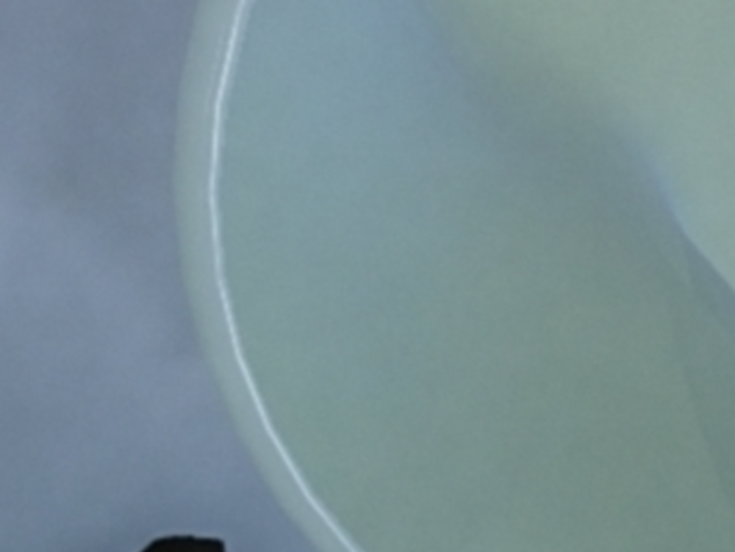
Depth reading at the spot at pixel column 18, row 264? Give it in cm. Answer in a sentence.
From the lens, the spot at pixel column 18, row 264 is about 13.7 centimeters away.
At what distance from the camera does the spot at pixel column 112, row 42 appear? Give it in cm. Answer in a sentence.
Along the camera's viewing axis, the spot at pixel column 112, row 42 is 13.6 centimeters out.
What's the distance to the spot at pixel column 59, row 439 from the camera position? Give it in cm. Answer in a sentence.
From where the picture was taken, the spot at pixel column 59, row 439 is about 14.2 centimeters away.
Please report the distance between the lens and the spot at pixel column 76, row 203. Give it in cm. Answer in a sentence.
The picture puts the spot at pixel column 76, row 203 at a depth of 13.8 centimeters.
How far does the spot at pixel column 18, row 264 sit from the spot at pixel column 112, row 42? Give it in cm. Answer in a sentence.
Measured point to point, the spot at pixel column 112, row 42 and the spot at pixel column 18, row 264 are 1.4 centimeters apart.
